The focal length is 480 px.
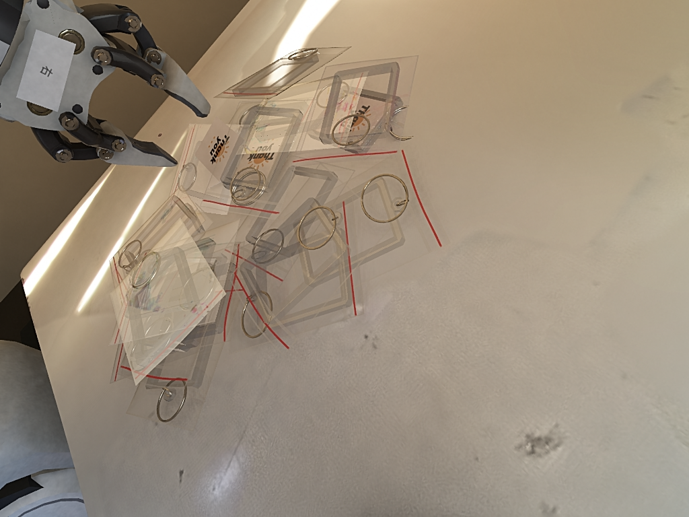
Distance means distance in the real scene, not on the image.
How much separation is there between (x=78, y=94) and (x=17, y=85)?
0.03 m

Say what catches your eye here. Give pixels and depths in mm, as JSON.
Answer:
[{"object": "bagged keychain", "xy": [278, 301], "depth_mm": 253}]

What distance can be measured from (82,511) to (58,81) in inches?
17.66

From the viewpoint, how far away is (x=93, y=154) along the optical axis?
312mm

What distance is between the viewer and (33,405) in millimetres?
473

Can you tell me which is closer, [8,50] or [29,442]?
[8,50]

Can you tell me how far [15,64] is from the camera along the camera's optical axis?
252 mm

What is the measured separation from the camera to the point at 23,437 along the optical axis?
1.467ft

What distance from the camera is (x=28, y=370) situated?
0.51 meters

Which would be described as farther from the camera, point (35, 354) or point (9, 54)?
point (35, 354)

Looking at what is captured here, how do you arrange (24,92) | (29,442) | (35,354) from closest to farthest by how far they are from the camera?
(24,92) < (29,442) < (35,354)

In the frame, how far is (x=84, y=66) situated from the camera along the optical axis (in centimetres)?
27.1

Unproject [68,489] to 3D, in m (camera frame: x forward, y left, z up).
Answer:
(0.484, 0.279, -0.233)

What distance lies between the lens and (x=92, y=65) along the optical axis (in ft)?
0.89

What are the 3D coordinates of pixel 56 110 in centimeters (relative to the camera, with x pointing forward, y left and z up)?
(27.4, 16.5, 8.5)

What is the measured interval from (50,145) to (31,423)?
1.017 feet

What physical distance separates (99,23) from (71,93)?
0.04m

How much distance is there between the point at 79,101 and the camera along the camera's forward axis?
27.9 cm
